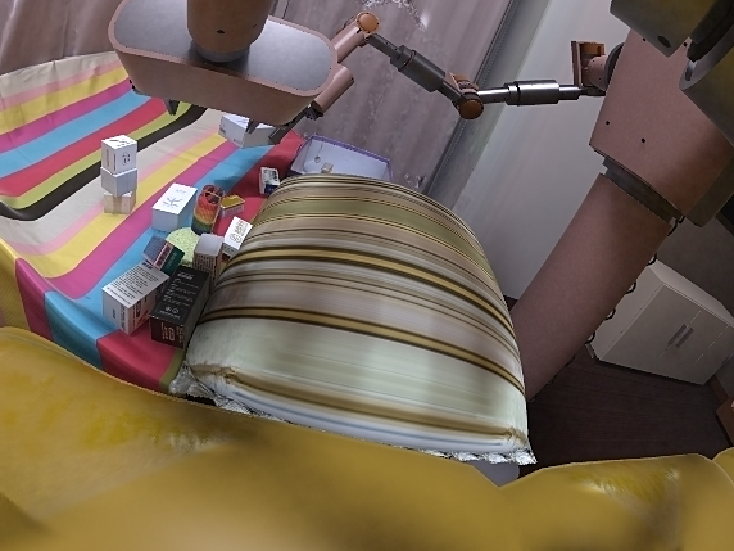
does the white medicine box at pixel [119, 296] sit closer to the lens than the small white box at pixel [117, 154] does yep
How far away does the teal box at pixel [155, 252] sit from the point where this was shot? approximately 34.5 cm
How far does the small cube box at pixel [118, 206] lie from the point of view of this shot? approximately 42.5 cm
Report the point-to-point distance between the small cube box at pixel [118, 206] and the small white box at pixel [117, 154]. approximately 8.2 cm
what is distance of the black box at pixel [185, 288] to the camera approximately 33.4 cm
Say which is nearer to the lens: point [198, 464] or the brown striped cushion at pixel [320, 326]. point [198, 464]
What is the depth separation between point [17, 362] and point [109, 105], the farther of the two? approximately 45.4 cm
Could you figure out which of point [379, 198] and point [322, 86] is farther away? point [379, 198]
